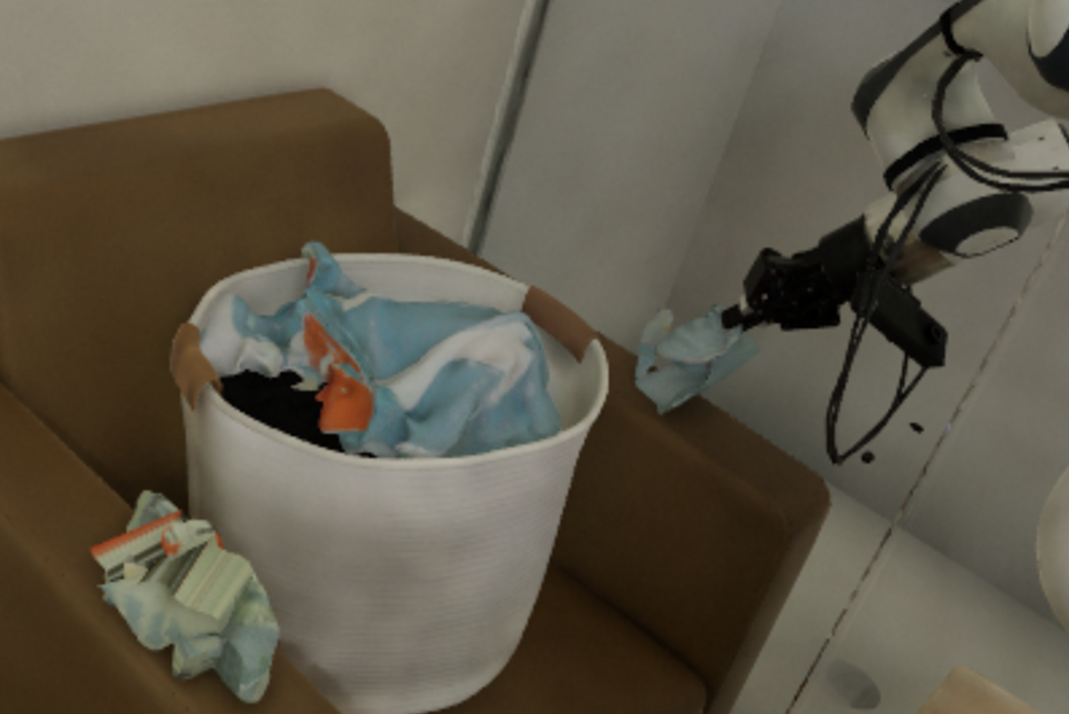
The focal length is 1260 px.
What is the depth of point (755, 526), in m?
1.295
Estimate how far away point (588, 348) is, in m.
1.264
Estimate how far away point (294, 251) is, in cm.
141.3
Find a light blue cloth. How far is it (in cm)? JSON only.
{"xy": [690, 351], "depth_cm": 129.8}
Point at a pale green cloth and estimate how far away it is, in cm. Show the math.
Location: (168, 556)
Edges: (126, 533), (269, 676)
Apparent size = √((269 - 126)² + (676 - 533)²) = 202 px
Actual size ≈ 15.8 cm
Depth = focal length · actual size / apparent size = 1260 · 15.8 / 202 = 98.6 cm
